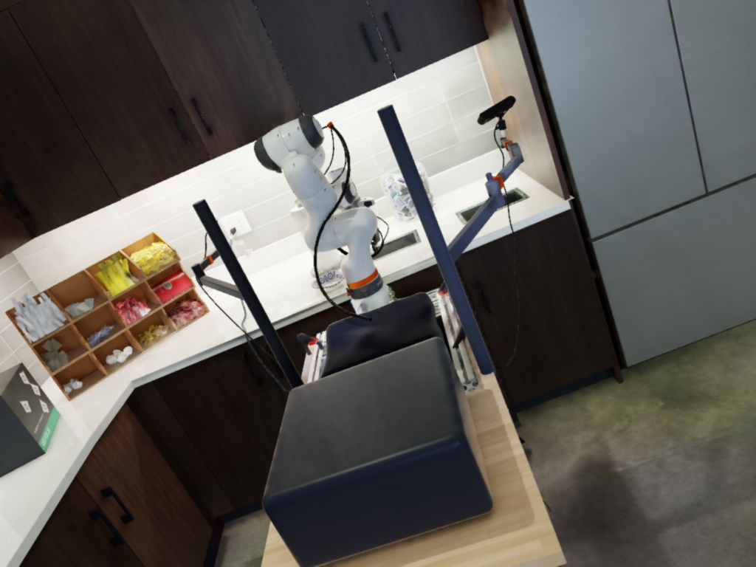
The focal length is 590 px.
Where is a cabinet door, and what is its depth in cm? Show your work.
Position in the image: (119, 128)
Edge pixels: (67, 109), (157, 55)
Apparent size = √((157 - 67)² + (109 - 55)²) = 105 px
Real size ≈ 42.7 cm
Depth = focal length × real size / apparent size = 590 × 42.7 / 105 = 239.9 cm
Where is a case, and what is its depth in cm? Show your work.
Position in the image: (373, 456)
Edge pixels: (265, 486), (473, 421)
Apparent size = √((473 - 265)² + (486 - 421)²) = 218 px
Real size ≈ 43.7 cm
Depth = focal length × real size / apparent size = 590 × 43.7 / 218 = 118.3 cm
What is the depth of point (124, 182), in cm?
246.9
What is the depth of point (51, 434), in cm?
213.0
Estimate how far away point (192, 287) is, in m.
2.646
